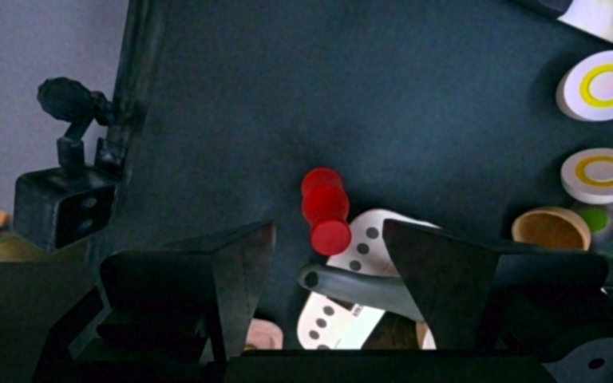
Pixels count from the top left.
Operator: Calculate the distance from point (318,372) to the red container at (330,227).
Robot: Roughly 92 mm.
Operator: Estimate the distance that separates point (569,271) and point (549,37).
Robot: 175 mm or so.
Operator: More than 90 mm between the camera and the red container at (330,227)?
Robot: yes
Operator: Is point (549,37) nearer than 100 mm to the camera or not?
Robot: no
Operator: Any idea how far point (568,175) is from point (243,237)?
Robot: Around 226 mm, point to point.
